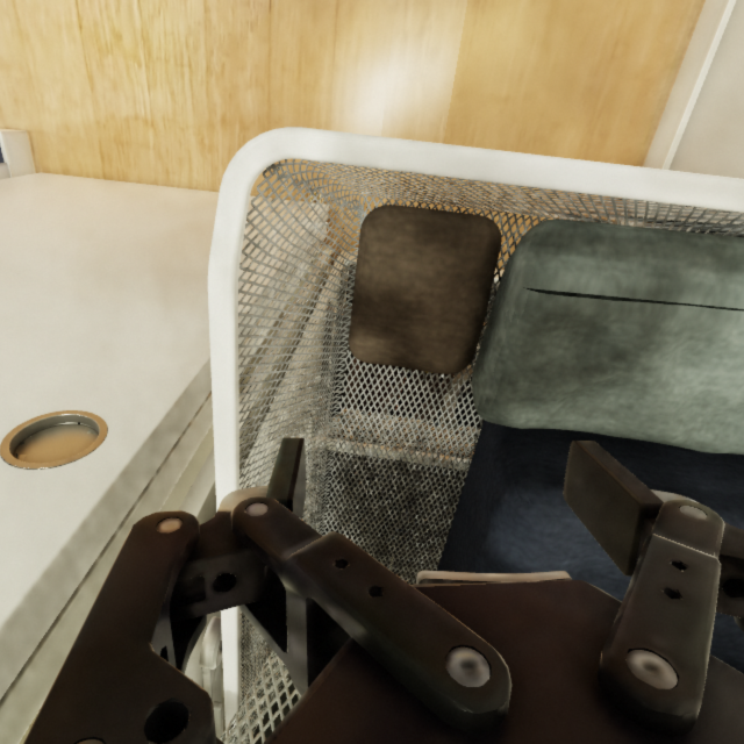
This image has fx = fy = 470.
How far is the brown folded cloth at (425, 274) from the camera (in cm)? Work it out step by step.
Real span ≈ 10.4 cm
Edges: (413, 368), (434, 209)
Apparent span = √((434 − 413)² + (368 − 209)²) = 160 px
Depth = focal length × real span ÷ apparent span = 470 × 10.4 ÷ 160 = 30.6 cm
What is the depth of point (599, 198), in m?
0.22
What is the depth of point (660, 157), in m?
0.94
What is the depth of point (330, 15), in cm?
94.0
